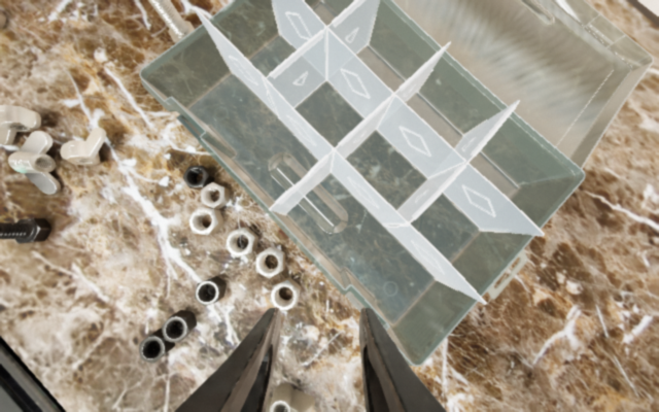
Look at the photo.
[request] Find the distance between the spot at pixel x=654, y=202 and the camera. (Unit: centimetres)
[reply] 20.3 centimetres
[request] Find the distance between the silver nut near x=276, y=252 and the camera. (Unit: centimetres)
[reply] 17.4 centimetres
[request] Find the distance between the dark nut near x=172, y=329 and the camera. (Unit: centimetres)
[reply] 16.9 centimetres
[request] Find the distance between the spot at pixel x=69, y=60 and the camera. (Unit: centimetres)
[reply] 20.0 centimetres
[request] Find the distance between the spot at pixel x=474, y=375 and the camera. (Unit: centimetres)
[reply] 17.9 centimetres
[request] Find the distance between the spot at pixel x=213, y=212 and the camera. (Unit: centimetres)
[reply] 17.6 centimetres
